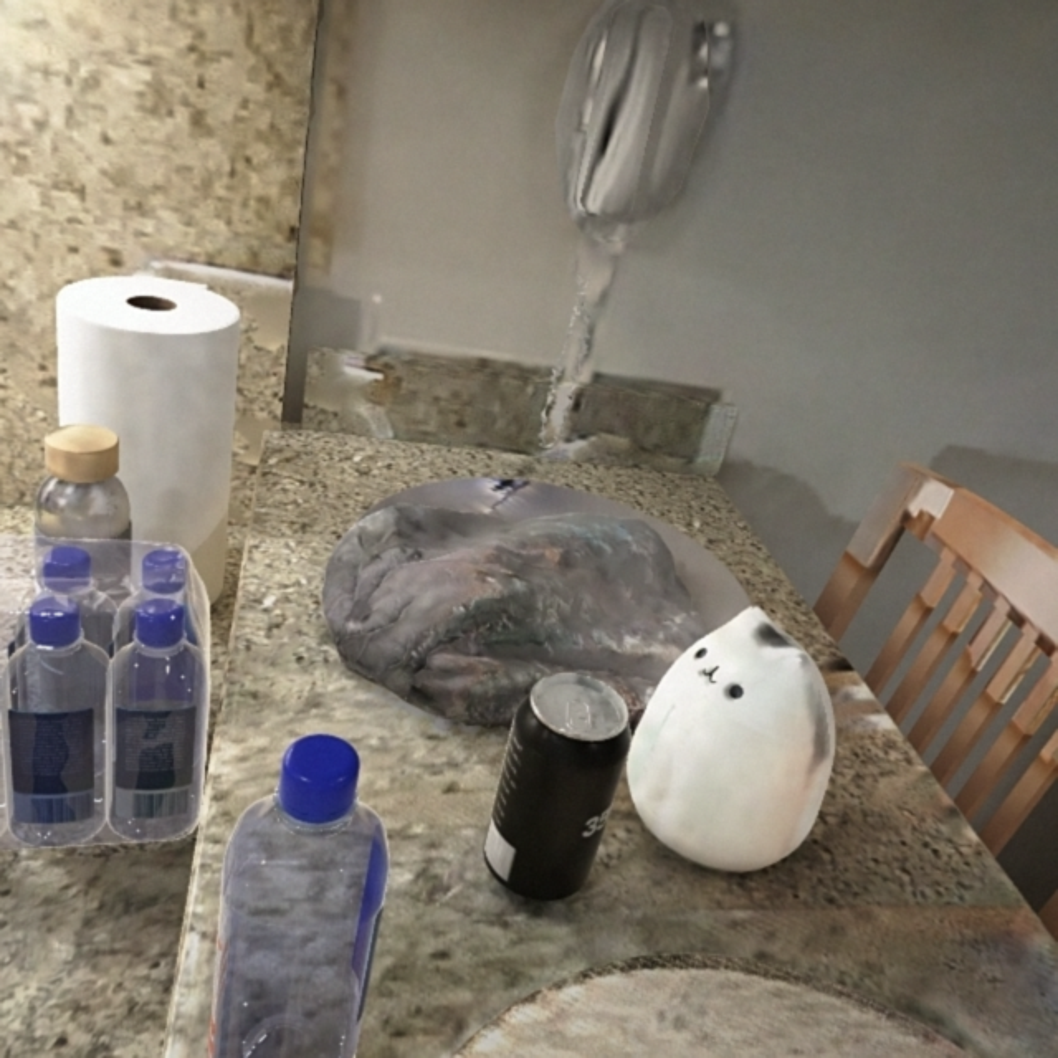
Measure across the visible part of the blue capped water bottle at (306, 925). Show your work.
Physical size ≈ 6.1 cm
Edges: (218, 918), (378, 932)
Size in the image = √((378 - 218)² + (932 - 918)²) = 161 px
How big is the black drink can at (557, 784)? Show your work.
Physical size ≈ 12.8 cm
Edges: (525, 897), (588, 676)
Size in the image = √((588 - 525)² + (897 - 676)²) = 230 px
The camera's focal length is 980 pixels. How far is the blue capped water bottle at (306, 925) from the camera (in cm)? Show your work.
Depth = focal length · physical size / size in the image = 980 · 6.1 / 161 = 37.1 cm
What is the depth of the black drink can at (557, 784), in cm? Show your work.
Depth = focal length · physical size / size in the image = 980 · 12.8 / 230 = 54.5 cm
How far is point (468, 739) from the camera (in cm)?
66.9
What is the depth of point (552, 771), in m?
0.508
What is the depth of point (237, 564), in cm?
101.9
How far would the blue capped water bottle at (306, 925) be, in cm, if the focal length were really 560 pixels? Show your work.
Depth = focal length · physical size / size in the image = 560 · 6.1 / 161 = 21.2 cm
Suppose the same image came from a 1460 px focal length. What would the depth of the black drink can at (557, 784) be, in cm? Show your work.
Depth = focal length · physical size / size in the image = 1460 · 12.8 / 230 = 81.3 cm
